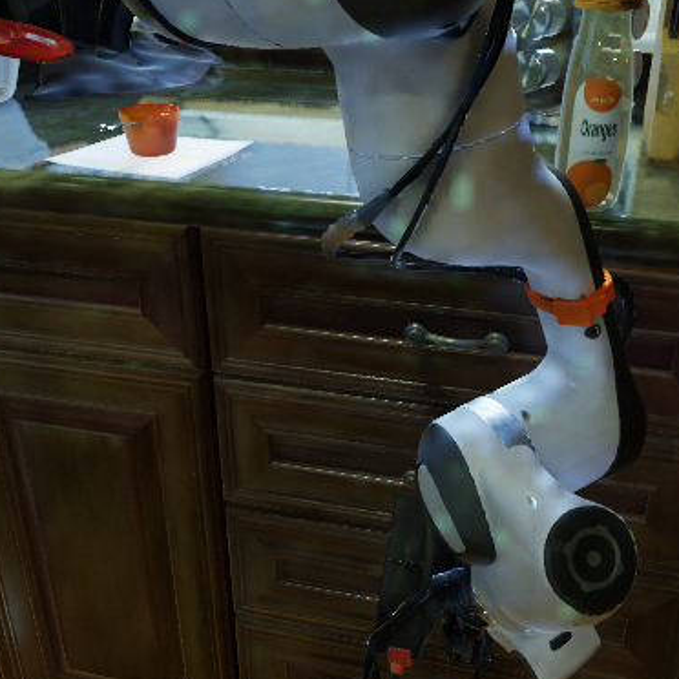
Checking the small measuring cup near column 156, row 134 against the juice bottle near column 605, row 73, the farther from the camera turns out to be the small measuring cup.
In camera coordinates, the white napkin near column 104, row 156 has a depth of 916 millimetres.
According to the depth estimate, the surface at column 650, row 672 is 915 millimetres from the camera.
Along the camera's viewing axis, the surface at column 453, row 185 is 484 millimetres out.
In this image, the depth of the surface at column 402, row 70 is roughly 455 millimetres.
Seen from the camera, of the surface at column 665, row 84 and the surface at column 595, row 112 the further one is the surface at column 665, row 84.
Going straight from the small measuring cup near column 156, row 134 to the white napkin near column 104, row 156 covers 67 millimetres.
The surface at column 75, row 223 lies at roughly 882 millimetres from the camera.
